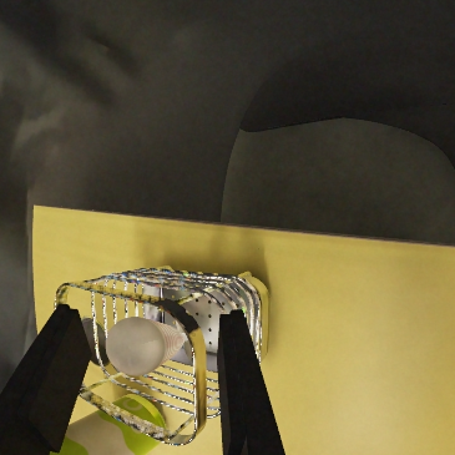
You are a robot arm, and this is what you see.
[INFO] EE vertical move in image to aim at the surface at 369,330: Down.
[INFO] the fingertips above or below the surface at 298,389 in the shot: Above.
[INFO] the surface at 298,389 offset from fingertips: Right: 89 millimetres, down: 114 millimetres, forward: 49 millimetres.
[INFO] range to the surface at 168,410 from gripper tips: 213 millimetres.
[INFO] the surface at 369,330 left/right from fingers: Right: 126 millimetres.
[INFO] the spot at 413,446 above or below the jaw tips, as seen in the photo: Below.
